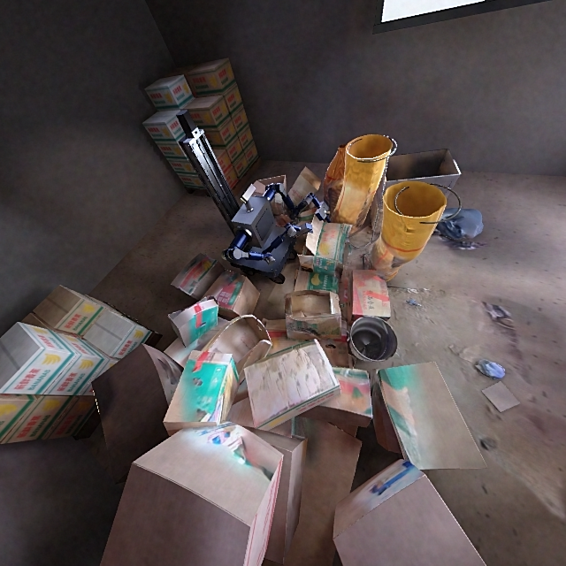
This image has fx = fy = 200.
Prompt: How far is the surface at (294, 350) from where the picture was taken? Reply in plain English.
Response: About 3.7 ft from the camera.

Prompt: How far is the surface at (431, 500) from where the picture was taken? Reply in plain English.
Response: About 2.3 ft from the camera.

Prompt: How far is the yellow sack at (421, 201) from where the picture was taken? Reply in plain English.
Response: About 4.3 ft from the camera.

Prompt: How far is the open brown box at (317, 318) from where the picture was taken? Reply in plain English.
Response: About 4.7 ft from the camera.

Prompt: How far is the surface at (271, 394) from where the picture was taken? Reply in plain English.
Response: About 3.3 ft from the camera.

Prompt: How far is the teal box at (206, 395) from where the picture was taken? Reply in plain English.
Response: About 3.2 ft from the camera.

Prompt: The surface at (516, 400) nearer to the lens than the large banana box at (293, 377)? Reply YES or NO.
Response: NO

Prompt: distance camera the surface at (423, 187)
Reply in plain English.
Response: 4.1 ft, roughly.

